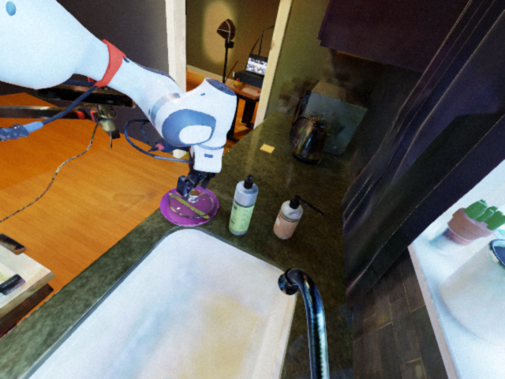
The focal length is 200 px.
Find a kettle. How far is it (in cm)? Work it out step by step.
Position in the image: (308, 152)
Edges: (291, 127), (325, 144)
Size in pixels = sqrt((325 - 291)**2 + (144 - 127)**2) = 38 px
Real size ~ 21.1 cm
Depth = focal length * real size / size in pixels = 200 * 21.1 / 38 = 111.1 cm
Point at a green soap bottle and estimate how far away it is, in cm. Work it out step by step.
Position in the image: (239, 228)
Edges: (232, 206), (252, 210)
Size in pixels = sqrt((252 - 232)**2 + (210 - 206)**2) = 20 px
Real size ~ 5.7 cm
Depth = focal length * real size / size in pixels = 200 * 5.7 / 20 = 57.0 cm
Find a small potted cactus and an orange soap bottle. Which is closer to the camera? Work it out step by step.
Small potted cactus: at (449, 237), depth ~ 32.6 cm
Orange soap bottle: at (288, 216), depth ~ 57.7 cm
Comparison: 32.6 < 57.7
Answer: small potted cactus
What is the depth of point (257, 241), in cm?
62.1
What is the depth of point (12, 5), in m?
0.171
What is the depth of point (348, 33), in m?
0.642
